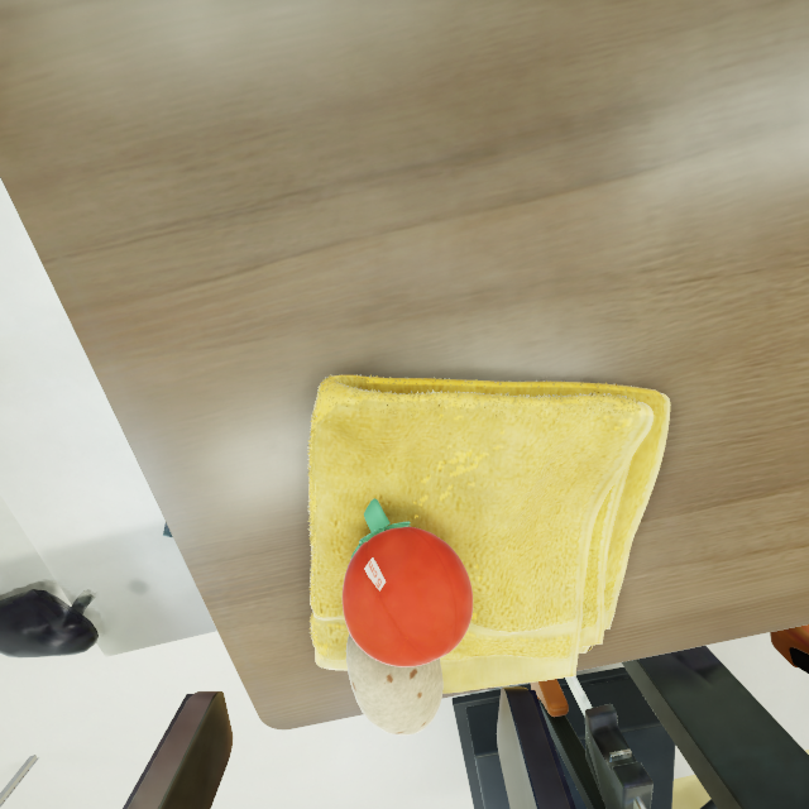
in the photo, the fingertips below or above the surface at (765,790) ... above
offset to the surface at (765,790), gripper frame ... right 28.9 cm / down 26.1 cm / forward 10.2 cm
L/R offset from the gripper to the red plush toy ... right 0.6 cm
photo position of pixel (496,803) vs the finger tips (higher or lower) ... lower
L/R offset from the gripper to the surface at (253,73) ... left 4.9 cm
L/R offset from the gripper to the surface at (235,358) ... left 7.0 cm
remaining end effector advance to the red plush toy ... 3.0 cm
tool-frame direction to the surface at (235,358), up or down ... up
